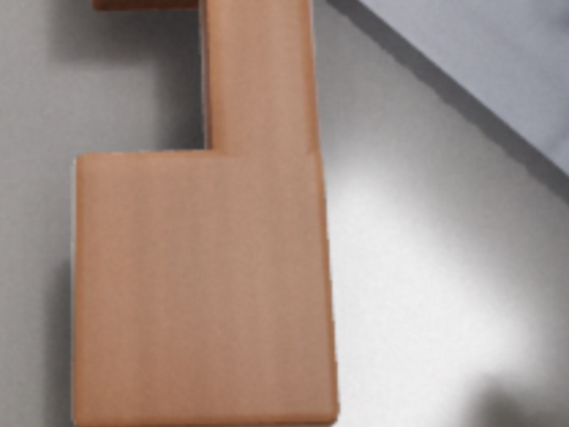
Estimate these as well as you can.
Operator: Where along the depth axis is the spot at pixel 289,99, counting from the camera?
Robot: approx. 8.7 centimeters
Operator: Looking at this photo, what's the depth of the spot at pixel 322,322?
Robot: approx. 8.2 centimeters
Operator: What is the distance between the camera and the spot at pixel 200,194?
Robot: approx. 8.4 centimeters
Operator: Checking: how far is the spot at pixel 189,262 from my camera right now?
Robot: approx. 8.2 centimeters
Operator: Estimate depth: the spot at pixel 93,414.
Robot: approx. 7.9 centimeters
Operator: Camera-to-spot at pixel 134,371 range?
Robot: approx. 8.0 centimeters
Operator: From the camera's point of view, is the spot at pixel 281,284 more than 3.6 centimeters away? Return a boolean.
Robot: true
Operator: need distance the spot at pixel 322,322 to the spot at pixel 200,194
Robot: approx. 1.3 centimeters
